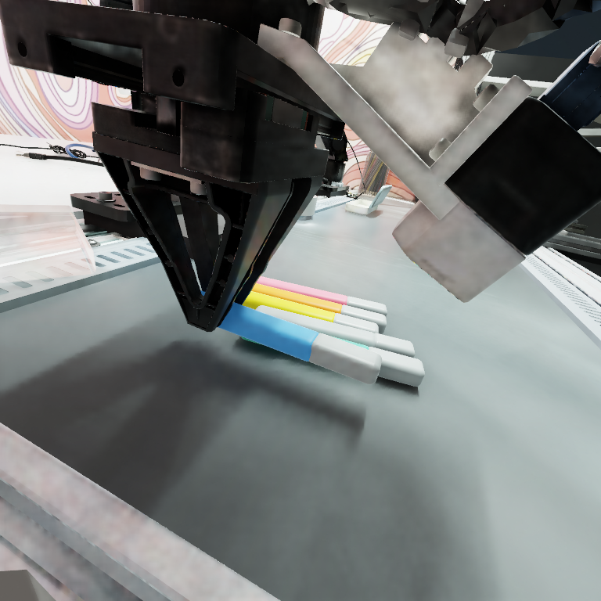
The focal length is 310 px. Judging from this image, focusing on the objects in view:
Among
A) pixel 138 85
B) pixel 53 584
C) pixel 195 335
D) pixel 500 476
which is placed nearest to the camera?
pixel 53 584

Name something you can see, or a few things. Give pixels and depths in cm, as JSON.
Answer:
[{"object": "blue highlighter", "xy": [299, 344], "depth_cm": 13.0}, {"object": "pale case", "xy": [364, 203], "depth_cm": 75.6}]

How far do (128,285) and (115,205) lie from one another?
0.377ft

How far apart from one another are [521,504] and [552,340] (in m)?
0.180

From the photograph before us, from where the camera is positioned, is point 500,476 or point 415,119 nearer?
point 415,119

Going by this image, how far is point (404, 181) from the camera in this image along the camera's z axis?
0.081 metres

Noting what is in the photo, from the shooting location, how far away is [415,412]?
0.455 feet

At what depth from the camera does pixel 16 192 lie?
32.3 cm

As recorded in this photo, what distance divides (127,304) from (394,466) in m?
0.160

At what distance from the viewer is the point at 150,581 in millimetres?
72

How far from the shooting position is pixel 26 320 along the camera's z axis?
5.86 inches

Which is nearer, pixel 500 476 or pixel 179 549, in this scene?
pixel 179 549

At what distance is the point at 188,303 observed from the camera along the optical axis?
13.8 centimetres

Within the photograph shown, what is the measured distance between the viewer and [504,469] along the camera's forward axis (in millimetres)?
119

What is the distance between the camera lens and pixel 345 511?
0.094m

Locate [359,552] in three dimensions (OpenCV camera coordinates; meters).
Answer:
(0.016, 0.070, 0.085)

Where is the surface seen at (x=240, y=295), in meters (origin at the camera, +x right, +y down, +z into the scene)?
(-0.029, -0.002, 0.146)

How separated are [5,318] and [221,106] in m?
0.160
